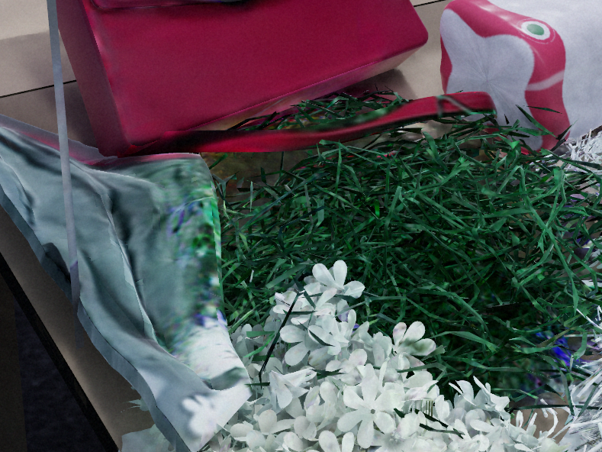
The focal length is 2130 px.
Question: Checking: how far is the grey green cloth at x=140, y=272 from my camera right now (metres)?
Answer: 1.18

Question: What is the depth value of the surface at x=565, y=160 (metres)?
Answer: 1.27

Question: Find the distance between the surface at x=327, y=3 and the grey green cloth at x=140, y=272. Report lengths in metres.
Answer: 0.27

Question: Compared with the surface at x=281, y=58, is the surface at x=523, y=382 farther from the camera?
Answer: no

